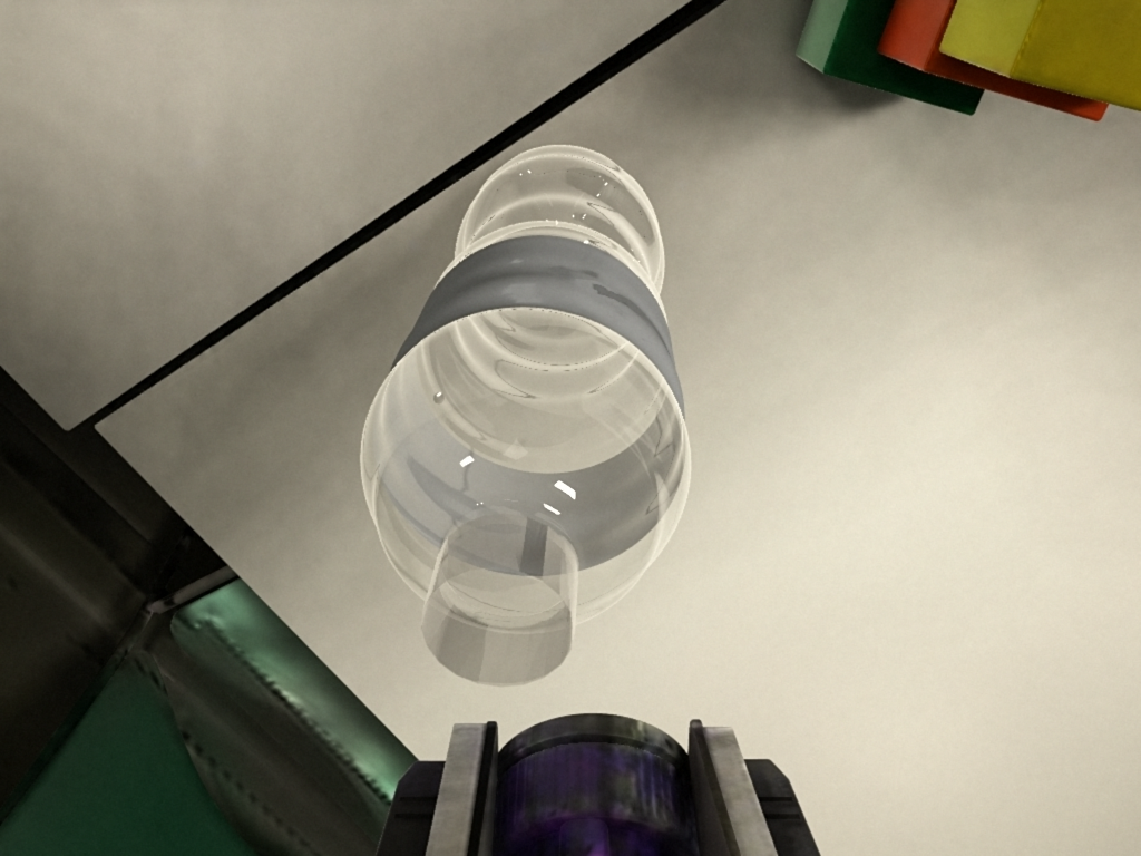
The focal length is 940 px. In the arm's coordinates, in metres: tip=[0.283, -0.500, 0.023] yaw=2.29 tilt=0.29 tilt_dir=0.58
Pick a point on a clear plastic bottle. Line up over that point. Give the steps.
Clear plastic bottle: at (506, 496)
Spot straight below the gripper: (597, 589)
Gap right in the image ≈ -0.018 m
Gap up in the image ≈ 0.022 m
Image right, in the arm's axes = (cos(yaw), sin(yaw)) = (cos(2.29), sin(2.29)) = (-0.659, 0.752)
Image up, in the arm's axes = (-sin(yaw), cos(yaw)) = (-0.752, -0.659)
Move = gap right × image right + gap up × image up = -0.018 × (-0.659, 0.752) + 0.022 × (-0.752, -0.659) = (-0.005, -0.028) m
New position = tip + move = (0.283, -0.500) + (-0.005, -0.028) = (0.278, -0.528) m
Distance to move = √((-0.005)² + (-0.028)²) = 0.028 m
Lined up to begin with (within 0.02 m)? 0.028 ≥ 0.02, so no
